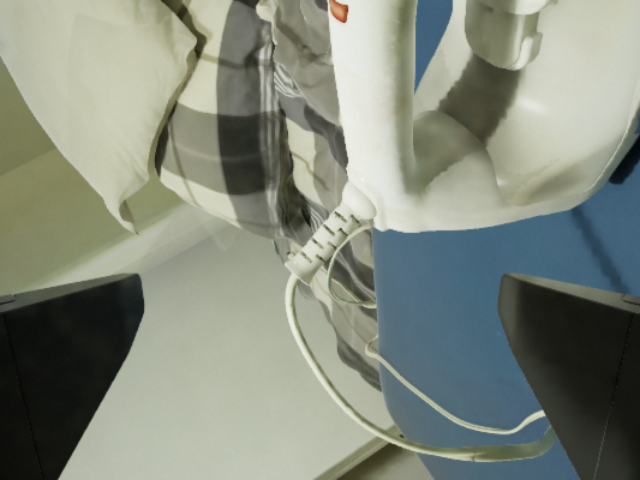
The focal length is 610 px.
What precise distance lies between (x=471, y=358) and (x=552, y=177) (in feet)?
1.240

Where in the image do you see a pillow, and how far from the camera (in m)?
[88,65], 0.859 m

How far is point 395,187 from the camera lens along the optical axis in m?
0.255

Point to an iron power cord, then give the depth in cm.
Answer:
(333, 237), 26.8 cm

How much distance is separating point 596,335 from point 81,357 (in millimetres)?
93

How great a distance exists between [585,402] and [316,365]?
17.5 cm

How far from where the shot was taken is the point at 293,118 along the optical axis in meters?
0.845

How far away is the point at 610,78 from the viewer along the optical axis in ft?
0.767

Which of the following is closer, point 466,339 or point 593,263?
point 593,263

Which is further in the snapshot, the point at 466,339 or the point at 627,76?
the point at 466,339

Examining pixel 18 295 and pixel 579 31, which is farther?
pixel 579 31

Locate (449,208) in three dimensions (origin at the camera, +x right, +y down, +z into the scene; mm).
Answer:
(57, -14, 267)

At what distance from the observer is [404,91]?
218mm

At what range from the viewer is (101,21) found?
2.690ft

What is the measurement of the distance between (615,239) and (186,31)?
2.018ft

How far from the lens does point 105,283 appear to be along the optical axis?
127 millimetres

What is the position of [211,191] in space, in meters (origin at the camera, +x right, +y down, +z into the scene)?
(-0.167, -0.075, 0.953)

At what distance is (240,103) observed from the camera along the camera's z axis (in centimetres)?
82.0

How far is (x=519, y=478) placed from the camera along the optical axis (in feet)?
2.169
